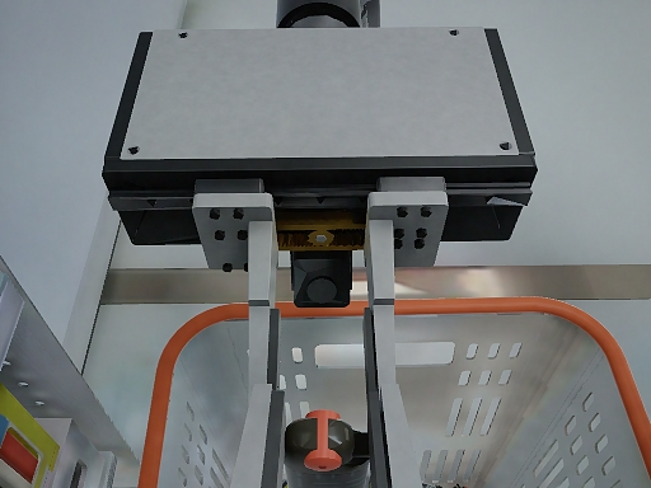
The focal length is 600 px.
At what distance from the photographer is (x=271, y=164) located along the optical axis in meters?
0.21

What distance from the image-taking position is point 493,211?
0.751 feet

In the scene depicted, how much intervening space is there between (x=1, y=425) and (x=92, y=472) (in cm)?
12.1

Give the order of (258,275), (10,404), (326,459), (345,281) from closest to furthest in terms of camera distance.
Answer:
(326,459), (258,275), (345,281), (10,404)

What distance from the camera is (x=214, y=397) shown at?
0.49 meters

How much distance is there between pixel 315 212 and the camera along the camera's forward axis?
0.741 feet

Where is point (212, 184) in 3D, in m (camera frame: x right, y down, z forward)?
(-0.039, -0.020, 0.208)

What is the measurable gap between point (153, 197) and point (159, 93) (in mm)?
47

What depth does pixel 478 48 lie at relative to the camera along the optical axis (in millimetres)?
248

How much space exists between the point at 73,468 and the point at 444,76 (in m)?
0.31

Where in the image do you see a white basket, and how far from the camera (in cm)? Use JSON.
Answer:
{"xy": [549, 370], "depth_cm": 48.9}

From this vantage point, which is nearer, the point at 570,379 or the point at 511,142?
the point at 511,142

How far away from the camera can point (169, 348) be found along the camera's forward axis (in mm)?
433

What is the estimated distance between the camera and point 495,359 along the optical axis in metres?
0.49

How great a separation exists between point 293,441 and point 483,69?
0.17 meters

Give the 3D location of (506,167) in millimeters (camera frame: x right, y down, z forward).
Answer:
(63, -27, 209)

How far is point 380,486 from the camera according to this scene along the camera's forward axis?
0.375 ft

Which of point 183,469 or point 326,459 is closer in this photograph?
point 326,459
